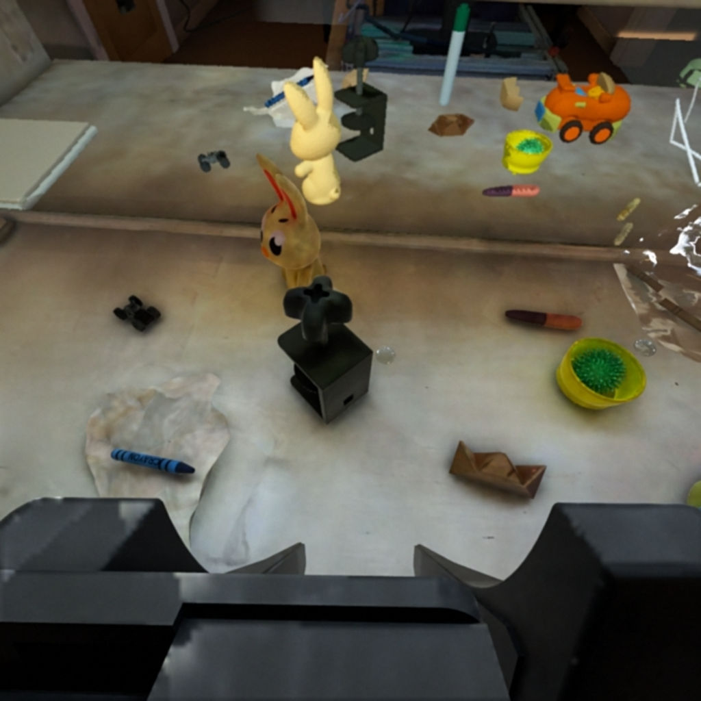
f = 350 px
With the yellow rabbit toy at x=282, y=234 set to zero depth, the small black toy at x=143, y=317 sits at 5.3 centimeters.
The segment joining the black clamp at x=342, y=378 and the green spiky ball at x=599, y=371 has a length of 21.5 centimeters.
The surface at x=185, y=414 appears at a camera distance of 25.6 centimeters.
A straight line from the small black toy at x=143, y=317 to the surface at x=567, y=413 would be 39.4 centimeters long.
A straight line from the yellow rabbit toy at x=282, y=234 to the blue crayon at x=155, y=464 would be 19.0 centimeters long.
The nearer to the camera, of the blue crayon at x=155, y=464 and the green spiky ball at x=599, y=371, is the blue crayon.
The nearer to the camera, of the surface at x=198, y=298 and the surface at x=553, y=94, is the surface at x=553, y=94.
